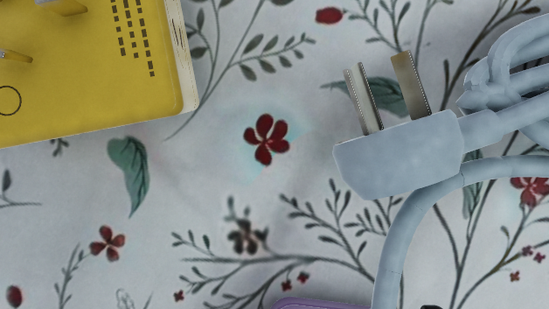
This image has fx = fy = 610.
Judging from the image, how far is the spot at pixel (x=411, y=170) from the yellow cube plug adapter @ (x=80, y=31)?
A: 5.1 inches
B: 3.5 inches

B

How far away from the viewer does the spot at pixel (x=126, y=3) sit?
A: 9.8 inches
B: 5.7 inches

B

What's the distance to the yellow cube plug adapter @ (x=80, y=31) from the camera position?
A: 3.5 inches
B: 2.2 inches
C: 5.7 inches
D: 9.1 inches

C

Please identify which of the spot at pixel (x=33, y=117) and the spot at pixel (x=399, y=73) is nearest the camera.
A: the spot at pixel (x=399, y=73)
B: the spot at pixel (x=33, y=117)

B

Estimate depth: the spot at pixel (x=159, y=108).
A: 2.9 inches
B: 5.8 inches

B

